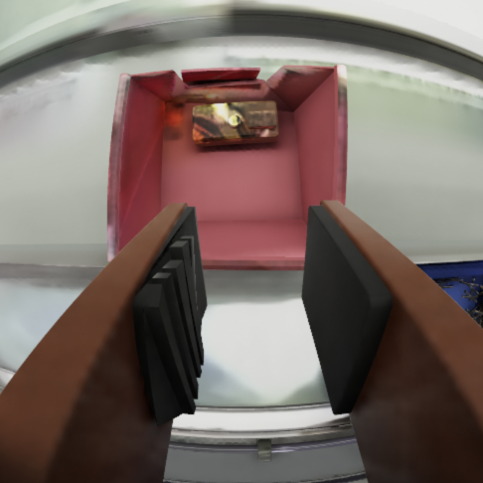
For alignment with the brown rectangular block @ x=207, y=117, would you move the gripper left or right? Answer: left
For alignment with point x=85, y=48, would you move the gripper left or right? Answer: left
For alignment with point x=275, y=54, would you move the gripper left or right? Answer: right
how far till the fingertips are even with the brown rectangular block @ x=207, y=117
In mm, please. Answer: 143 mm
